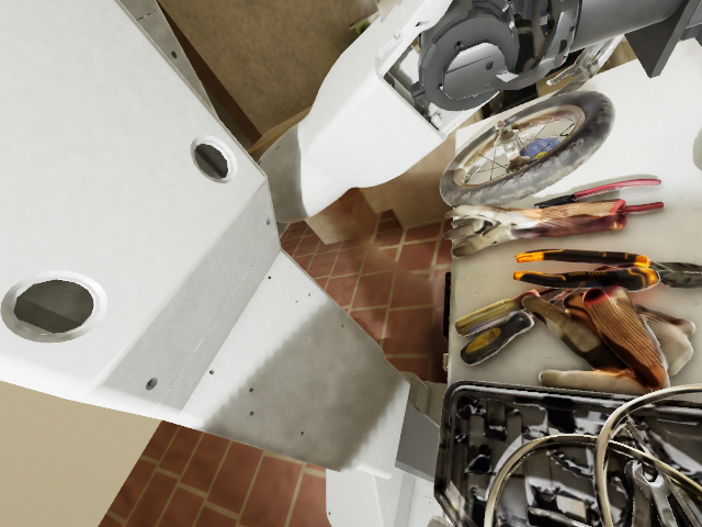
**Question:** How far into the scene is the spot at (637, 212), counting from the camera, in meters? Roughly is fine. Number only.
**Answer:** 0.35

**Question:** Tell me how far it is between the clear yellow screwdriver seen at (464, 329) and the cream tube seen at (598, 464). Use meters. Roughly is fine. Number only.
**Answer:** 0.18

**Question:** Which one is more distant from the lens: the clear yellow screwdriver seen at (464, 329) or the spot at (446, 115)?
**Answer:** clear yellow screwdriver seen at (464, 329)

